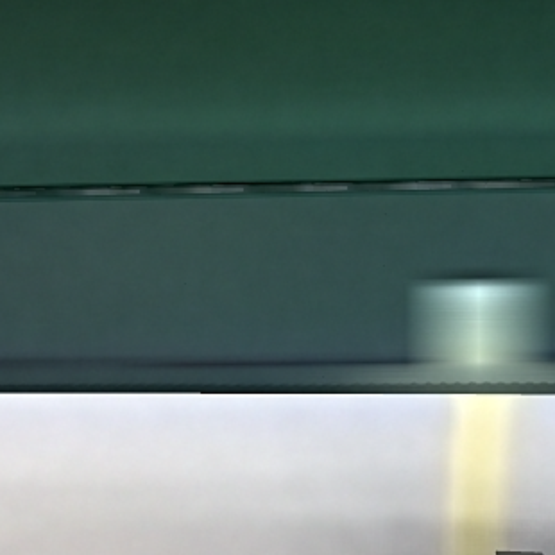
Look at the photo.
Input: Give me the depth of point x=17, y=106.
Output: 197 mm
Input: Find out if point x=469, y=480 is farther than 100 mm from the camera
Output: yes
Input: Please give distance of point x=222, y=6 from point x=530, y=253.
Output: 65 mm
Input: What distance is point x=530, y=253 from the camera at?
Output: 193 mm
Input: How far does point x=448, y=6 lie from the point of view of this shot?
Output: 193 mm
